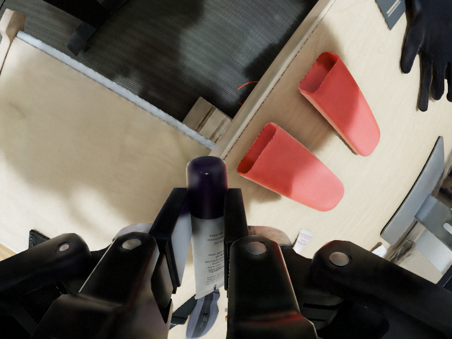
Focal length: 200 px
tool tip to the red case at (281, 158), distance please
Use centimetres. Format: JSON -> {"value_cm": 7.4}
